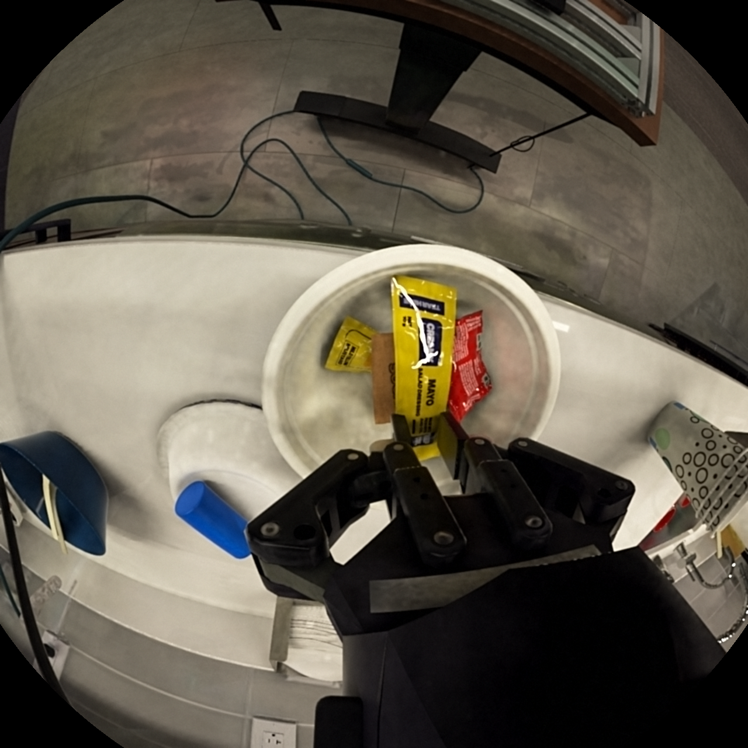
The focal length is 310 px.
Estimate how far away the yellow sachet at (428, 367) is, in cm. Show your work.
Real size ~ 2.8 cm
Edge pixels: (395, 367), (451, 367)
Size in pixels = 451 - 395 = 56 px
Depth = focal length * real size / size in pixels = 310 * 2.8 / 56 = 15.5 cm
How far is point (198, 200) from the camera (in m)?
0.827
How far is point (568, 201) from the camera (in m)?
0.874
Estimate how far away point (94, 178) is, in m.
0.699
